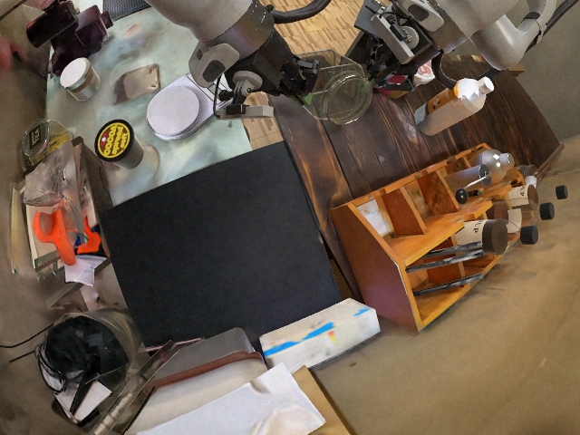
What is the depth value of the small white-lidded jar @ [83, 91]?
0.481m
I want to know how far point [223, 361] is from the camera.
0.312m
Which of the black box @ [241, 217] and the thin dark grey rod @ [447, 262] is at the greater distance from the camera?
the black box
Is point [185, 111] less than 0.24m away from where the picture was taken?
no
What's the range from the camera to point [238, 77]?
0.293m
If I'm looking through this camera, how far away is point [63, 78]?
0.428m
